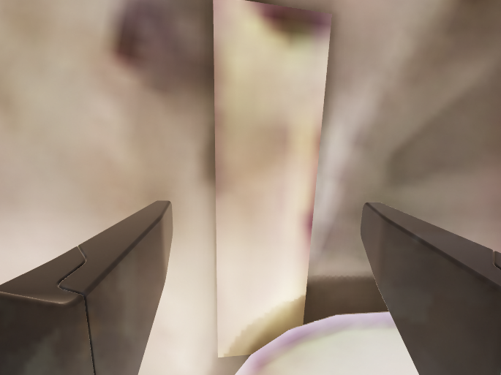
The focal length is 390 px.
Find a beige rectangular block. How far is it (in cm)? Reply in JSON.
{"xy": [257, 126], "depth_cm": 10.8}
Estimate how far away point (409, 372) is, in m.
0.131
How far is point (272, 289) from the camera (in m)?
0.124
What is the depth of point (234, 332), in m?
0.129
